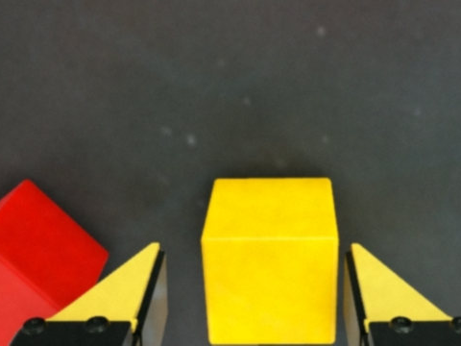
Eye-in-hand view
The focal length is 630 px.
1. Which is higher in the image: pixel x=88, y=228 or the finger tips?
pixel x=88, y=228
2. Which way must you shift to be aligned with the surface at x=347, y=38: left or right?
right
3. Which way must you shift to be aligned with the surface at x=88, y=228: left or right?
left
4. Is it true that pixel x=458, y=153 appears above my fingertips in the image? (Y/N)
Y
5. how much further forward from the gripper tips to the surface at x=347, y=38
about 2.1 cm
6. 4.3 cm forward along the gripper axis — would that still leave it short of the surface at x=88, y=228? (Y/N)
N
